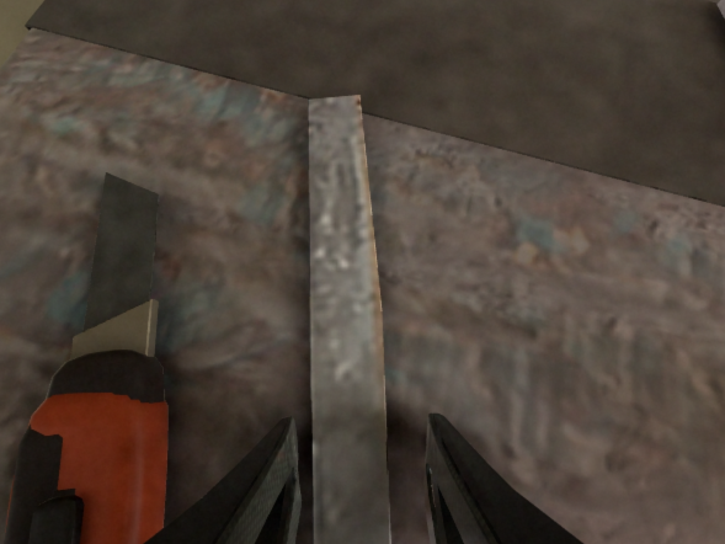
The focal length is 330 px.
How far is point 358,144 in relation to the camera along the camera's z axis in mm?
123

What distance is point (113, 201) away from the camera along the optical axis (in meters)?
0.112

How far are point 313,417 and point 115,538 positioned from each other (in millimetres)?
50

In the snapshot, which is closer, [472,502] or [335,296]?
[472,502]

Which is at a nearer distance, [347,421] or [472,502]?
[472,502]

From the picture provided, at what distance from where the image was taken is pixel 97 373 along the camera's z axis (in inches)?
3.54

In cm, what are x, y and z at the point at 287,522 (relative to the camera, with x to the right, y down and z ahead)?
(-1.7, 5.8, 7.7)

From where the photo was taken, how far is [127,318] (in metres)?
0.099

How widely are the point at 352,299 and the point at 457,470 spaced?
0.055 m

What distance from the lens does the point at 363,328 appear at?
0.336ft

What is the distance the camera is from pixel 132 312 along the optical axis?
99mm

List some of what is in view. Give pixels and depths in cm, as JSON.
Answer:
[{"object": "grey flat file", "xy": [352, 453], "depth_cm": 9.2}]

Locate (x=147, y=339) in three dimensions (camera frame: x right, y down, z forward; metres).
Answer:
(-0.061, 0.019, 0.097)

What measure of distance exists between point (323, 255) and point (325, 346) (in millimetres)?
29

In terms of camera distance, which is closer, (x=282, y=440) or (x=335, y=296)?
(x=282, y=440)

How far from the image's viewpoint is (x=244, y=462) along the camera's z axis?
70mm

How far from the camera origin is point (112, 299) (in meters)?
0.102

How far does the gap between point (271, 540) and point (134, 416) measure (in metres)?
0.046
